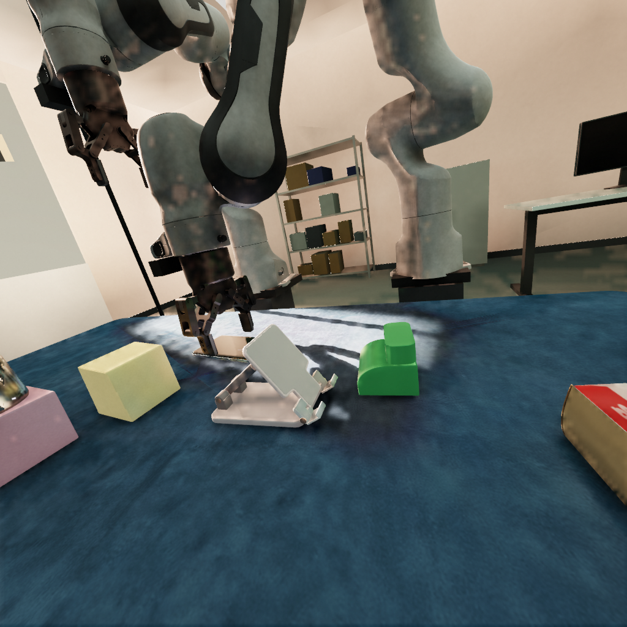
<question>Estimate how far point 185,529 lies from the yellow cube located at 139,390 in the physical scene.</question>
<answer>20.0 centimeters</answer>
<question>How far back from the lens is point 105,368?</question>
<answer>Approximately 31.8 centimeters.</answer>
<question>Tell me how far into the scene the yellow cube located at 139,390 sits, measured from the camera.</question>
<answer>33.7 centimeters.</answer>
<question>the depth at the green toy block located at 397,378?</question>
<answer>Approximately 28.0 centimeters.</answer>
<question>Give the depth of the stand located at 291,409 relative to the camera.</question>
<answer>Looks like 28.5 centimeters.</answer>
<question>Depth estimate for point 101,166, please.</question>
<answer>Its depth is about 45.1 centimeters.</answer>
